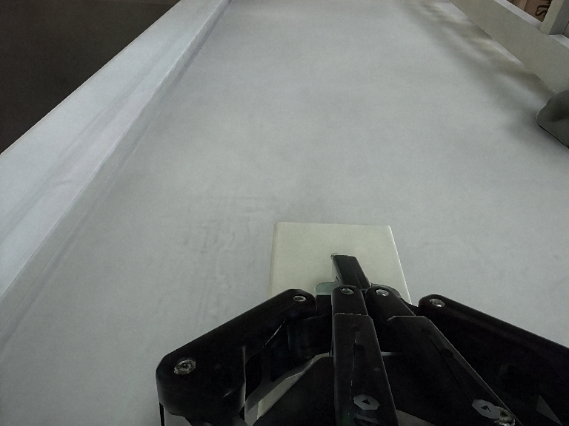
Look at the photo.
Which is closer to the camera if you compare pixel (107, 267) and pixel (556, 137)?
Looks like pixel (107, 267).

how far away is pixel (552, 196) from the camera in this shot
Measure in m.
About 0.258 meters from the camera.

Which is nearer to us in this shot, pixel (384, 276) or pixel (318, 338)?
Pixel (318, 338) is nearer the lens.

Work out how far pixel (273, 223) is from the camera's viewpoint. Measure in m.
0.224 meters, roughly.

